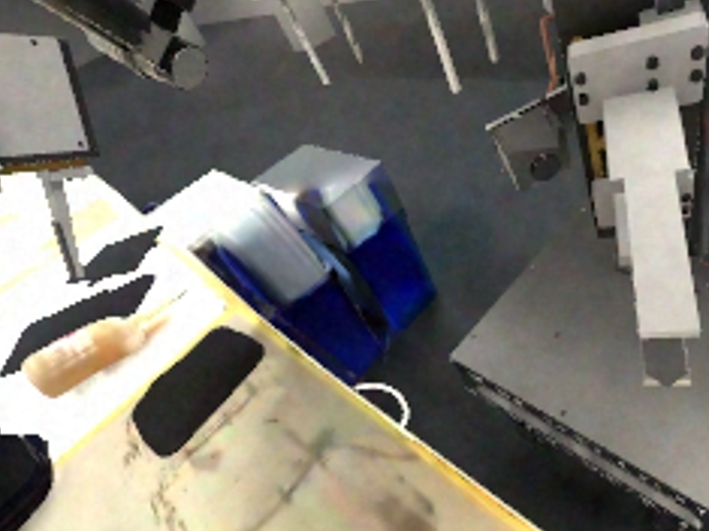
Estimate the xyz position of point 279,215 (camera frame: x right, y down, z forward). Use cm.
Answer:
(-13.9, -11.4, 113.9)

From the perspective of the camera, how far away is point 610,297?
0.78 metres

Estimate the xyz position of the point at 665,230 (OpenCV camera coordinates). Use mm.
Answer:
(82, -9, 103)

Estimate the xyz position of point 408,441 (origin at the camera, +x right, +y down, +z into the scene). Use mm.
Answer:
(51, 138, 358)

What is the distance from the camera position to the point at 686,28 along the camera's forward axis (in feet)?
0.34

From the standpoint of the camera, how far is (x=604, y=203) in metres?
0.17

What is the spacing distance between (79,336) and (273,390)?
278mm

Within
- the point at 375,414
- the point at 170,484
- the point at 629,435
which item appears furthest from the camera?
the point at 629,435

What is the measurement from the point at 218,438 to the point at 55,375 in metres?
0.26

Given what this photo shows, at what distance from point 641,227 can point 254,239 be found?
1055mm

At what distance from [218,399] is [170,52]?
0.42 metres

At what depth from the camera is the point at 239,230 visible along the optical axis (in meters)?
1.10

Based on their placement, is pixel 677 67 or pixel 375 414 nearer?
pixel 677 67

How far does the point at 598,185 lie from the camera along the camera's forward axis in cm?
16.7

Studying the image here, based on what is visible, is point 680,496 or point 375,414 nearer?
point 375,414

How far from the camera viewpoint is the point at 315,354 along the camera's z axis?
4.381 feet

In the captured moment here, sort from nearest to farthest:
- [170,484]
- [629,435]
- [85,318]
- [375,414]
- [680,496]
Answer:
[375,414] → [170,484] → [680,496] → [629,435] → [85,318]

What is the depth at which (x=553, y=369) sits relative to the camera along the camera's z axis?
2.427 feet

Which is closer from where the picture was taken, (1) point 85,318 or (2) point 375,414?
(2) point 375,414

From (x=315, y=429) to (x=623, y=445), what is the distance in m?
0.48

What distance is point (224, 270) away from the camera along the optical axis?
3.722ft

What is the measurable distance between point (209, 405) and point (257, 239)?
2.176 ft

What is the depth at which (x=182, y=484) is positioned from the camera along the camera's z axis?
0.45 m
